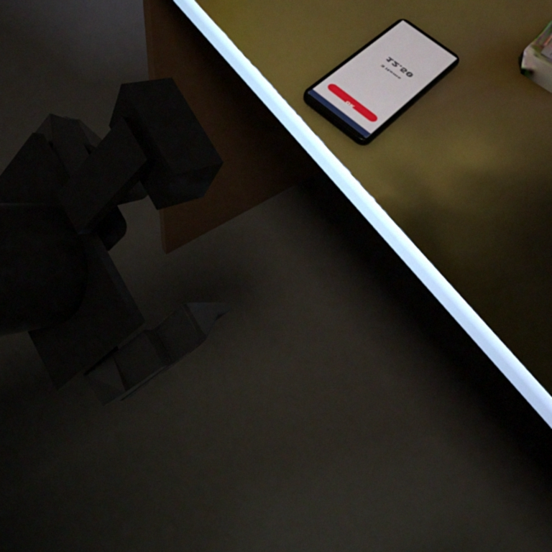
please estimate depth for the phone near (358,98)
(A) 9 inches (B) 20 inches
(B) 20 inches
Compute the depth of the spot at (120,489) in camera coordinates.
(A) 40 inches (B) 18 inches (C) 87 inches (D) 190 inches
(A) 40 inches
In terms of depth, which comes first from the camera: the spot at (435,333) or the spot at (108,435)?
(A) the spot at (435,333) (B) the spot at (108,435)
(B) the spot at (108,435)
Where along the depth axis is the spot at (198,357), counting from the camera?
(A) 28 inches (B) 45 inches
(B) 45 inches
